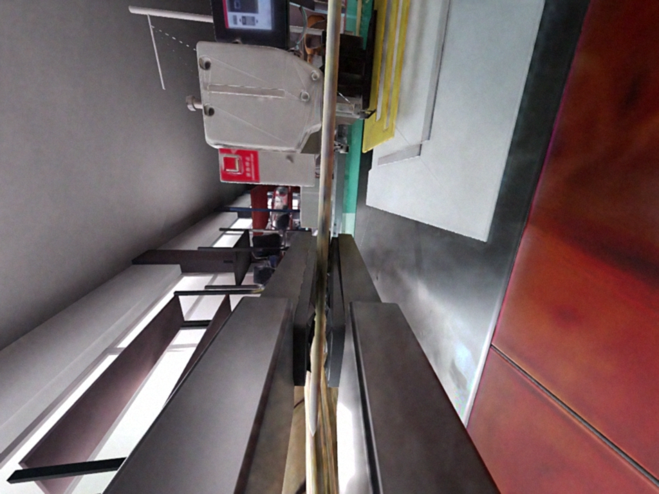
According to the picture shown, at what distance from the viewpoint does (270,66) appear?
0.258 m

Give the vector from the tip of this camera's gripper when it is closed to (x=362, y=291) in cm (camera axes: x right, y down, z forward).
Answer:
(0.8, 0.6, -3.0)

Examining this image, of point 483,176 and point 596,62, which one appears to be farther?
point 483,176

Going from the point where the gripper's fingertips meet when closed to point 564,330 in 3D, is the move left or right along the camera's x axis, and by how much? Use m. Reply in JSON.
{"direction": "right", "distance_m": 0.128}

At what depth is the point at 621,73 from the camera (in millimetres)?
96

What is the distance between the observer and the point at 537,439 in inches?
5.06

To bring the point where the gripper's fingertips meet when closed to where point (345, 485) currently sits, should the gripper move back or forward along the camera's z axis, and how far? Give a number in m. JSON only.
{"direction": "back", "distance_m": 0.047}

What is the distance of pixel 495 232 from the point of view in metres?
0.156

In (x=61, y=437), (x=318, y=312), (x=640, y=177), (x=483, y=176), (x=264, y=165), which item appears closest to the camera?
(x=318, y=312)

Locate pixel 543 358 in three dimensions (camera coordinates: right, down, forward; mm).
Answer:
(124, 65, 126)

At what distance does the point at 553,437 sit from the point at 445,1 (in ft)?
1.145

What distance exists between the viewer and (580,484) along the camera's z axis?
10.9 cm

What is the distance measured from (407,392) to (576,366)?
158mm

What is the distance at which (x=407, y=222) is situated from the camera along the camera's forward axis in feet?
0.928

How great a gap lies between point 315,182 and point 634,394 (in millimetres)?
793

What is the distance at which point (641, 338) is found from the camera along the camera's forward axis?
9.0 cm

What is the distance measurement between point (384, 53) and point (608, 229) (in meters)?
0.406

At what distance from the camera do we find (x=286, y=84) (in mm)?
264

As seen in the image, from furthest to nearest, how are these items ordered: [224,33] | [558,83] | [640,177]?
[224,33]
[558,83]
[640,177]

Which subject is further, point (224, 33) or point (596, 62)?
point (224, 33)

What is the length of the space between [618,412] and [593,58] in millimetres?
166

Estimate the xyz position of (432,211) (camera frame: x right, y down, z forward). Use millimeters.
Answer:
(108, -37, 226)

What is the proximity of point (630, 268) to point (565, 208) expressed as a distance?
3.8 centimetres

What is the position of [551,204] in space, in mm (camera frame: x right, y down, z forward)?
(125, -24, 122)

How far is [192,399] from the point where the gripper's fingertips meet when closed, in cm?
5.5

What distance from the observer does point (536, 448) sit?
5.07 inches
